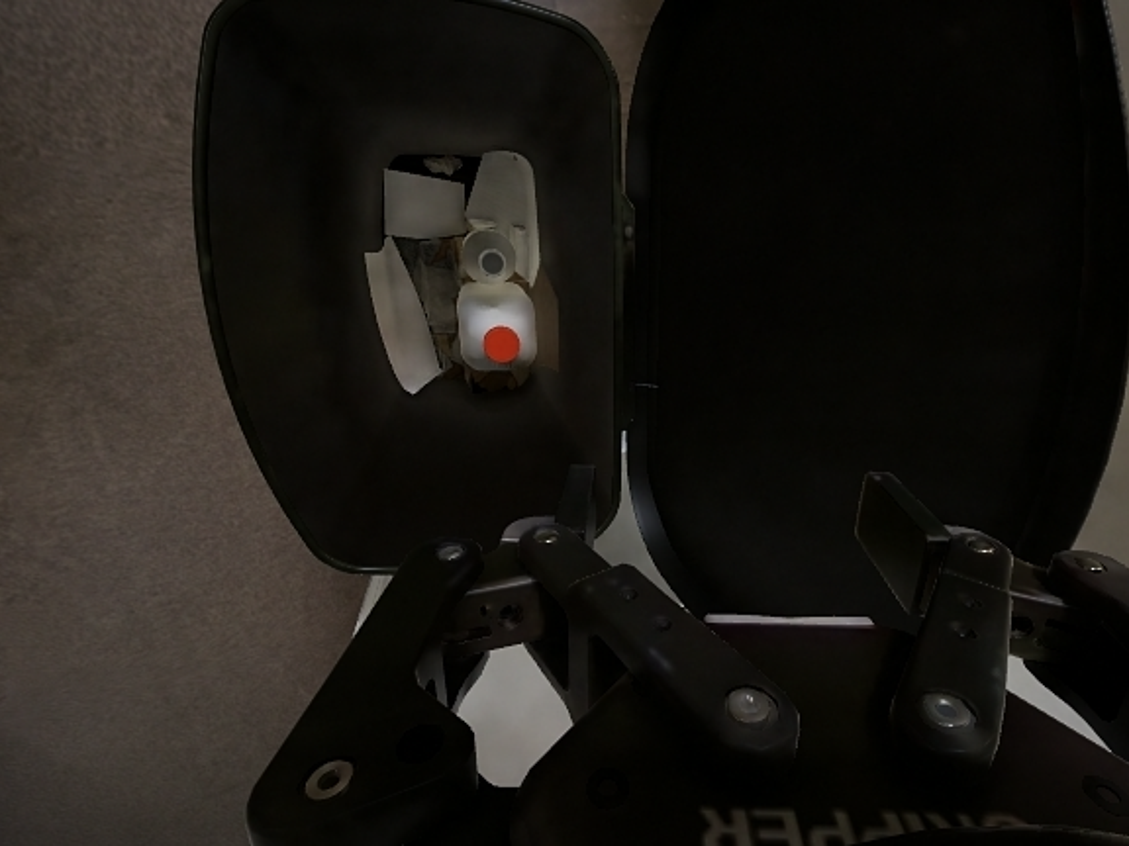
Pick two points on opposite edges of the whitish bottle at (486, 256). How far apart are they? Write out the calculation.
Actual size: about 6.6 cm
Edge pixels: (462, 244), (514, 270)
Apparent size = sqrt((514 - 462)^2 + (270 - 244)^2) = 58 px
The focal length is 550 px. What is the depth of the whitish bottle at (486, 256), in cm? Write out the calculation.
Distance = focal length * actual size / apparent size = 550 * 6.6 / 58 = 62.6 cm
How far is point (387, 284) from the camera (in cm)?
76.2
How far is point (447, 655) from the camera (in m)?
0.110
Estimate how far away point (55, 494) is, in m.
0.849
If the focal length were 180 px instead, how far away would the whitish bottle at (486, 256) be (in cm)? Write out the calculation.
Distance = focal length * actual size / apparent size = 180 * 6.6 / 58 = 20.5 cm
